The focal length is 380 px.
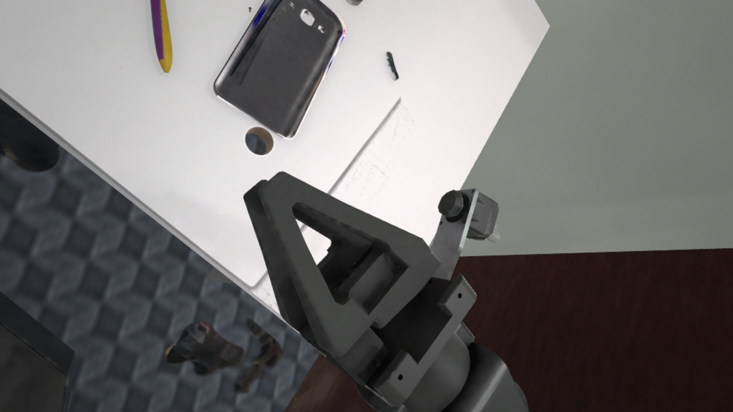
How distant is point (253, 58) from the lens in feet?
1.015

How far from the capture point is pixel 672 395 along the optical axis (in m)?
0.477

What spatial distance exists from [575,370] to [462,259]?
398 millimetres

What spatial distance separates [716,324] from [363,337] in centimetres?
56.7

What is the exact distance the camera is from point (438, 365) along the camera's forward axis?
0.647ft

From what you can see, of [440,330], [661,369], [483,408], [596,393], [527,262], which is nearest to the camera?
[440,330]

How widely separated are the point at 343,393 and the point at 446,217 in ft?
2.616

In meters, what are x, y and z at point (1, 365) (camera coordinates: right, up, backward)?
(-0.540, -0.236, -0.568)

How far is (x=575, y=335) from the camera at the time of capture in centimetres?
61.7

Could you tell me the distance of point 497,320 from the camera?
74.5 centimetres

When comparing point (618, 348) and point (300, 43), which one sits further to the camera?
point (618, 348)

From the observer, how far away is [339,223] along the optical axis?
0.593 ft

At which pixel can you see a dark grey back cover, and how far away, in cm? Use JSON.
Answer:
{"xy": [295, 59], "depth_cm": 33.0}

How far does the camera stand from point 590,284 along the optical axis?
66.2 centimetres

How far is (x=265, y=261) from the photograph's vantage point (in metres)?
0.206

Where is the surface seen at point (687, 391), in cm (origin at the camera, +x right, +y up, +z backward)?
(39.2, -22.7, -47.0)

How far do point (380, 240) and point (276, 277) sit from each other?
0.064 m

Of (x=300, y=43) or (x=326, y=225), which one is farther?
(x=300, y=43)
